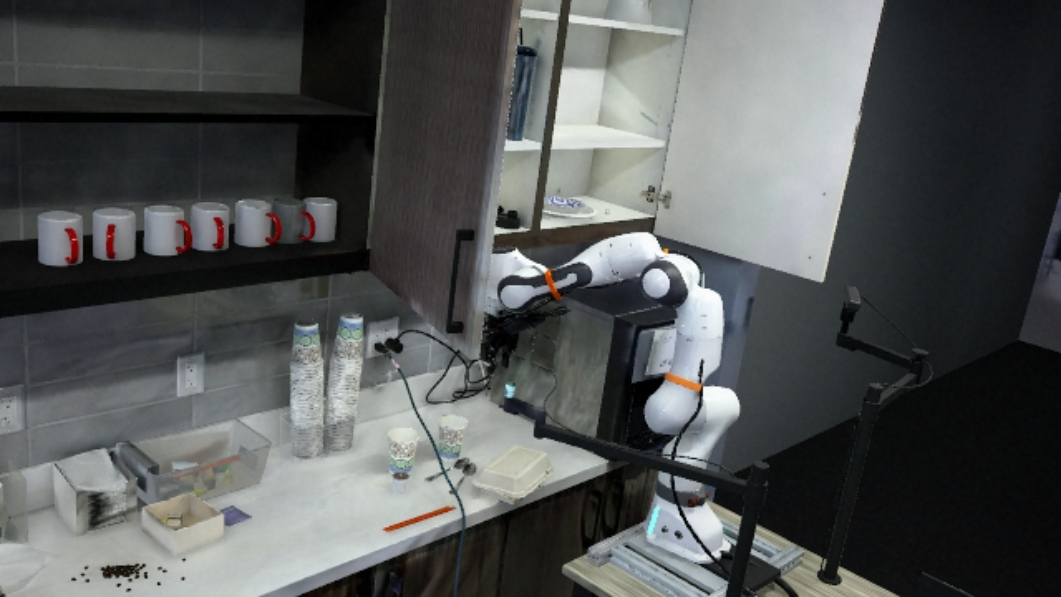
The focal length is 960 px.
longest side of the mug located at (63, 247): 0.12 m
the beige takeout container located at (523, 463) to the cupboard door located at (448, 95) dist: 1.12 m
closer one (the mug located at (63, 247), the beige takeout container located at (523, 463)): the mug
